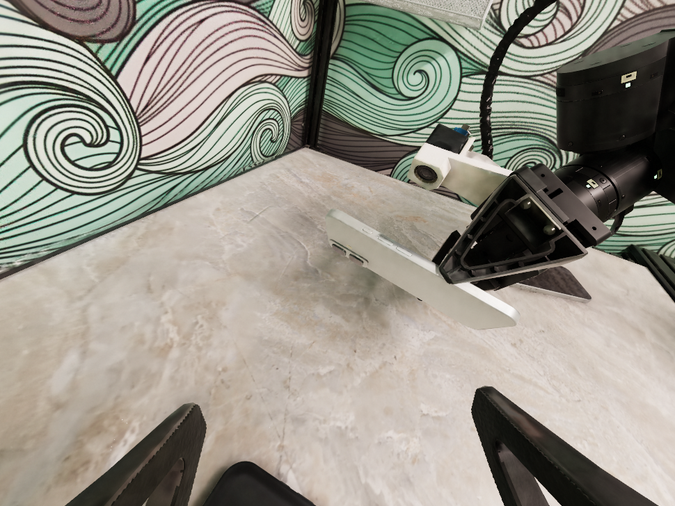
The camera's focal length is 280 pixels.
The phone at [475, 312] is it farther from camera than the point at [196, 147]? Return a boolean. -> False
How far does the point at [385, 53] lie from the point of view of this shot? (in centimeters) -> 56.6 centimeters.
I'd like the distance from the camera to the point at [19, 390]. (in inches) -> 7.3 inches.
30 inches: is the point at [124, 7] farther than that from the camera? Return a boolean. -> False
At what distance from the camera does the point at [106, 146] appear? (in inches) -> 12.6 inches.
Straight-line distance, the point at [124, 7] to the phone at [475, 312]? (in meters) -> 0.445 meters.
